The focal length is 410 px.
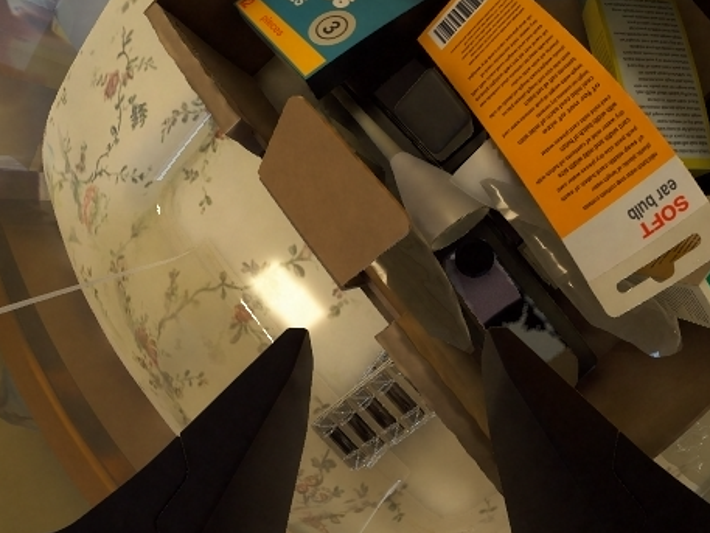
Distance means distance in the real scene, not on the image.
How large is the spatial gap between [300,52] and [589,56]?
117 mm

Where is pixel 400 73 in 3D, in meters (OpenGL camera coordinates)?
(0.020, 0.090, -0.174)

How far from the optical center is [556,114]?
0.385 ft

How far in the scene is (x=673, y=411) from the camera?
112 millimetres

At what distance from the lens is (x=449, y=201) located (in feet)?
0.539

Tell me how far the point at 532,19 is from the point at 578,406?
5.25 inches

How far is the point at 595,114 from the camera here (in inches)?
4.20

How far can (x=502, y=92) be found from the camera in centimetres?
13.2

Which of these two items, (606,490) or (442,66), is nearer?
(606,490)

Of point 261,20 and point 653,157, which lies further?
point 261,20

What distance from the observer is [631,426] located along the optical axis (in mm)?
126

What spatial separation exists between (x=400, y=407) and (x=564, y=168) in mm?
147

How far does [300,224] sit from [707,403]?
0.518 ft

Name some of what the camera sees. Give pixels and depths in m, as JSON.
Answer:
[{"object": "teal package", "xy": [356, 5], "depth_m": 0.155}, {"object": "razor cartridge tray", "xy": [396, 403], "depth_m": 0.208}]

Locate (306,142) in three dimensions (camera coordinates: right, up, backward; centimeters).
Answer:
(-1.5, 3.7, -11.8)

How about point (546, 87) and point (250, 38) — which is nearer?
point (546, 87)

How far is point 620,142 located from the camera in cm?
10.2

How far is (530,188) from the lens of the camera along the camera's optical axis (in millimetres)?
128
